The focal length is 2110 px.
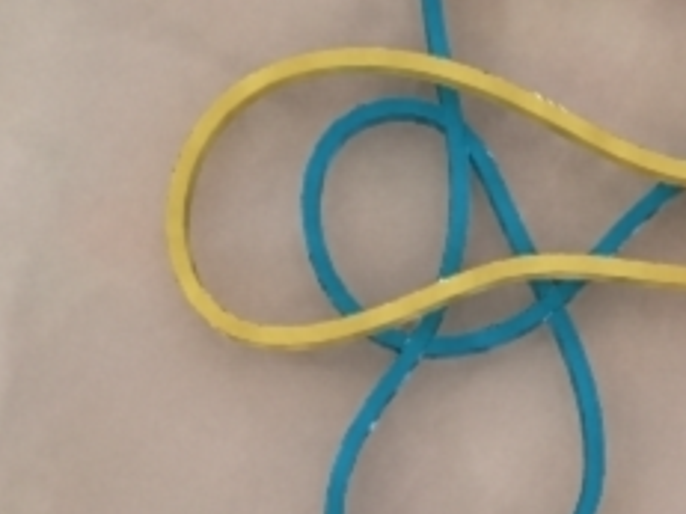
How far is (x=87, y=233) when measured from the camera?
223 mm

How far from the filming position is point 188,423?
0.219 metres

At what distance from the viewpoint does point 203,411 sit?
0.219 meters

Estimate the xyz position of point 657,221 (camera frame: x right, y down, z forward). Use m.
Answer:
(0.033, -0.004, 0.222)

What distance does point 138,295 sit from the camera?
0.222 meters

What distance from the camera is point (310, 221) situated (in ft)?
0.720

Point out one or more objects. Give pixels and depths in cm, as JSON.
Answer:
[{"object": "yellow rubber band", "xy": [268, 340], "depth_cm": 21.4}, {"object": "blue rubber band", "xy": [411, 343], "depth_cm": 21.6}]

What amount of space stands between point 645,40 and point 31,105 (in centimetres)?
6.6

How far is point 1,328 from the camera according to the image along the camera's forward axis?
0.726 feet

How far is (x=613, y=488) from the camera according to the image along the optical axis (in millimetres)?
216

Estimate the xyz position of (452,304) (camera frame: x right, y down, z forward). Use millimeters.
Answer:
(11, 5, 221)

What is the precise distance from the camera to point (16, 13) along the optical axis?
22.8 cm
